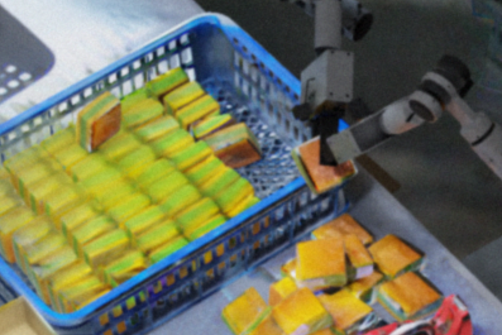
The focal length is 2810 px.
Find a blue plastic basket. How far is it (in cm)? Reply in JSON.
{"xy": [216, 43], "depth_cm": 485.2}
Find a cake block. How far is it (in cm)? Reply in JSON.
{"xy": [319, 176], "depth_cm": 439.9}
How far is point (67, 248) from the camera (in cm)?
452.8
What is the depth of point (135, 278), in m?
4.410
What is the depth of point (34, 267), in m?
4.494
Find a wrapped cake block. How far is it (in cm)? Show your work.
Pixel: (295, 317)
Edges: (280, 329), (320, 302)
Size in the image = sqrt((320 - 280)^2 + (329 - 302)^2) = 48 px
True size: about 7.6 cm
Depth = focal length * true size / size in the image = 2810 * 7.6 / 48 = 444.9 cm
